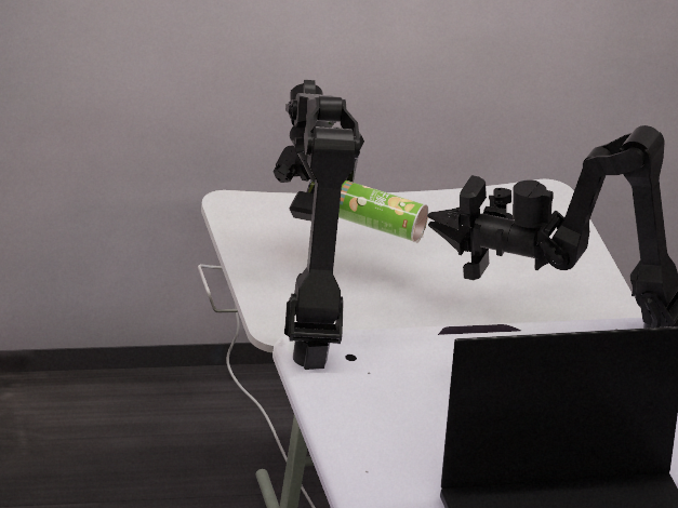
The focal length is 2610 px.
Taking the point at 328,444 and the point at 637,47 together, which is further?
the point at 637,47

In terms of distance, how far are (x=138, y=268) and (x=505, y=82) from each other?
0.819 m

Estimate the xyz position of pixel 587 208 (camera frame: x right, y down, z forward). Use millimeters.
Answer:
(412, -76, 4323)

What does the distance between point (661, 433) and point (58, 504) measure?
141.1 centimetres

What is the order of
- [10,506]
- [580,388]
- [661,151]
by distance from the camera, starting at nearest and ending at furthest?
[580,388], [661,151], [10,506]

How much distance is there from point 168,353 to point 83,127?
0.598m

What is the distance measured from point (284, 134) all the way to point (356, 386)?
3.370 feet

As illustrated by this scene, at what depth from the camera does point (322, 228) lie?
4148 mm

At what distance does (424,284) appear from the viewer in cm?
459.2

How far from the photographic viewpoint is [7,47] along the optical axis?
4847mm

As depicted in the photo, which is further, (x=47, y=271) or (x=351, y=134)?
(x=47, y=271)

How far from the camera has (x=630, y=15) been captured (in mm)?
5117

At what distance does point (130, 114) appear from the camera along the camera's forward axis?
4995mm

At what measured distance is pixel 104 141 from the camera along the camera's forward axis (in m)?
5.019

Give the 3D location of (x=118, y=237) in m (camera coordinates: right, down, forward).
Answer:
(-0.436, -0.033, 5.161)

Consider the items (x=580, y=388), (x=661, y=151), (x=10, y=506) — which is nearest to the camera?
(x=580, y=388)

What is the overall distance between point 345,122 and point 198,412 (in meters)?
1.253

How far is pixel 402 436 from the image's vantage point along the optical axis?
410.1 centimetres

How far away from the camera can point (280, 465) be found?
16.968ft

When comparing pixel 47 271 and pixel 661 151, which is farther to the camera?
pixel 47 271

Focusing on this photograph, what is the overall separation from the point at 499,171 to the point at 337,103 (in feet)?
3.767

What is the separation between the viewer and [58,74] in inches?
193.17

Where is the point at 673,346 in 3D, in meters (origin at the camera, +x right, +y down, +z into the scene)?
(0.513, 0.142, 3.998)
